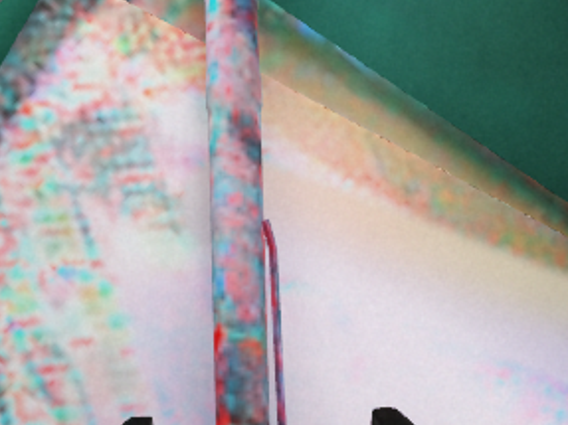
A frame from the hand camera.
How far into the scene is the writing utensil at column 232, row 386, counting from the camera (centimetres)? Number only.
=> 14.3
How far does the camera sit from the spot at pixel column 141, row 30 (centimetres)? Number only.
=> 15.2
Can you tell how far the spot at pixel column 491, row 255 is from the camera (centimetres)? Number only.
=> 15.4
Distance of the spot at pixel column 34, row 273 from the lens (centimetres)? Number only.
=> 15.0
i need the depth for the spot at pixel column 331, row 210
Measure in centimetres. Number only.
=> 15.3
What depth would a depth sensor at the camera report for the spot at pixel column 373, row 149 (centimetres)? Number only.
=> 15.4
